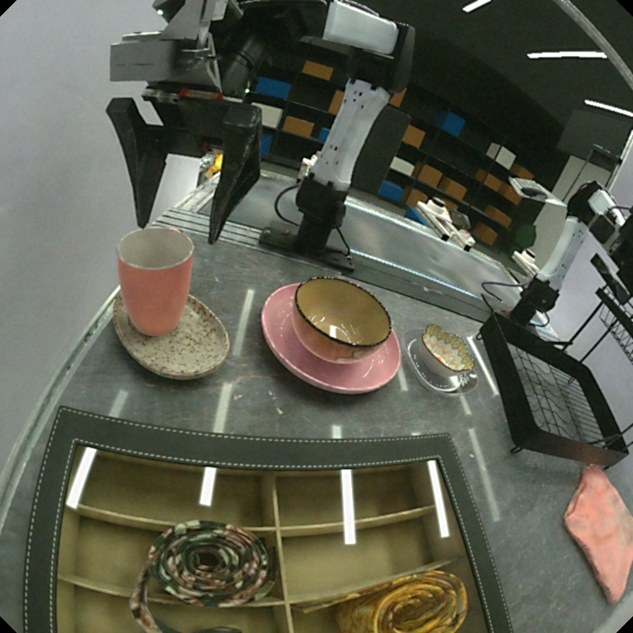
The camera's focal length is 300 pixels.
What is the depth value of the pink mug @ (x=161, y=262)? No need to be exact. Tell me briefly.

Around 32 cm.

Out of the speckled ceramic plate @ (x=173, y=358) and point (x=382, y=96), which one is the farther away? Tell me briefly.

Point (x=382, y=96), by depth.

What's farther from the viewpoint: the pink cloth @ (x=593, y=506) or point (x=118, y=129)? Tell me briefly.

The pink cloth @ (x=593, y=506) is farther.

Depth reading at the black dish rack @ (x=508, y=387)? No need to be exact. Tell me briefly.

It's about 41 cm away.

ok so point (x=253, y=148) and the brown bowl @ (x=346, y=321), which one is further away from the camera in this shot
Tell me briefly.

The brown bowl @ (x=346, y=321), it's more distant.

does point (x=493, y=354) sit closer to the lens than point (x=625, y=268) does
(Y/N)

N

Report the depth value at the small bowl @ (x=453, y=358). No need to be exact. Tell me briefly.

It's about 46 cm away.

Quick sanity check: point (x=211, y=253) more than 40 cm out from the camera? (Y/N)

Y

